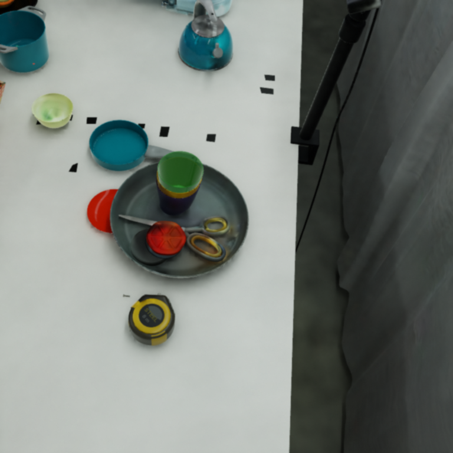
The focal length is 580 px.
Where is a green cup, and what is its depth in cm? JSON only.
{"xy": [176, 179], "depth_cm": 105.4}
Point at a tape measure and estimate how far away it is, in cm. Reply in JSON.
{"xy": [157, 312], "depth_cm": 93.1}
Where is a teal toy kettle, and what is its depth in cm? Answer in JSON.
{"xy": [195, 56], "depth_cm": 126.7}
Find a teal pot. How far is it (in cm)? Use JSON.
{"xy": [28, 23], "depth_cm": 125.4}
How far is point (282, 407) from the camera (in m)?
0.908
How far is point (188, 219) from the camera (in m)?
1.066
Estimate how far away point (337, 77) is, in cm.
105.2
